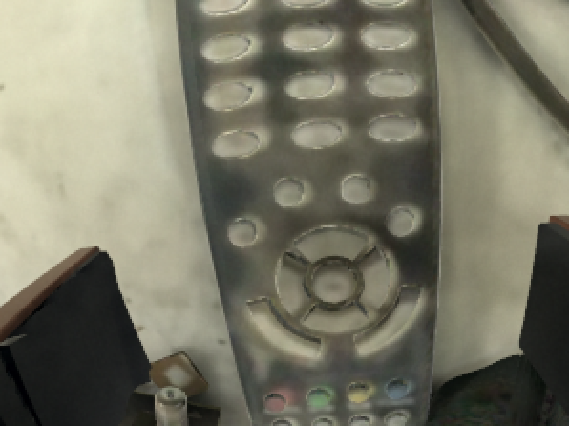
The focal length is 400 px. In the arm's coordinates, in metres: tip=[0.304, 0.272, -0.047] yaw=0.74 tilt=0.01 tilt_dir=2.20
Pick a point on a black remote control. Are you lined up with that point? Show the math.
Black remote control: at (298, 184)
Spot straight below the gripper: (325, 254)
Gap right in the picture: about -0.005 m
Gap up in the picture: about 0.015 m
Picture right, in the arm's axes = (cos(yaw), sin(yaw)) = (cos(0.74), sin(0.74)) = (0.738, 0.674)
Picture up, in the arm's axes = (-sin(yaw), cos(yaw)) = (-0.674, 0.738)
Move = gap right * picture right + gap up * picture up = -0.005 * (0.738, 0.674) + 0.015 * (-0.674, 0.738) = (-0.014, 0.008) m
Target = tip + move = (0.304, 0.272) + (-0.014, 0.008) = (0.290, 0.280) m
Distance to move = sqrt((-0.014)^2 + 0.008^2) = 0.016 m
Lined up (within 0.02 m)? 0.016 < 0.02, so yes
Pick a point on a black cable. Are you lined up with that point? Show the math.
Black cable: at (518, 54)
Spot straight below the gripper: (325, 254)
Gap right in the picture: about 0.050 m
Gap up in the picture: about 0.045 m
Picture right, in the arm's axes = (cos(yaw), sin(yaw)) = (cos(0.74), sin(0.74)) = (0.738, 0.674)
Picture up, in the arm's axes = (-sin(yaw), cos(yaw)) = (-0.674, 0.738)
Move = gap right * picture right + gap up * picture up = 0.050 * (0.738, 0.674) + 0.045 * (-0.674, 0.738) = (0.007, 0.067) m
Target = tip + move = (0.304, 0.272) + (0.007, 0.067) = (0.311, 0.339) m
Distance to move = sqrt(0.007^2 + 0.067^2) = 0.067 m
Lined up (within 0.02 m)? 0.067 >= 0.02, so no
